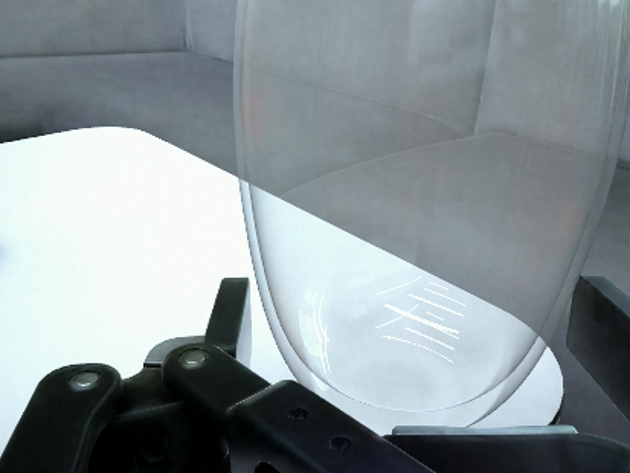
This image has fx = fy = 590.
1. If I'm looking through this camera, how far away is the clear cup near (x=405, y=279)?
11.2 centimeters
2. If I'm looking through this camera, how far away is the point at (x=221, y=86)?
137.5 centimeters
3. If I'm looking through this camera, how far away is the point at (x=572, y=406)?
47.1 centimeters
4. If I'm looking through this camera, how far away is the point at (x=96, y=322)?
20.5 centimeters
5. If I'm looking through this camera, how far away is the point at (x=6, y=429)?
16.2 centimeters
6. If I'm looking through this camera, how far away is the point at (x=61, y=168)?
33.8 centimeters
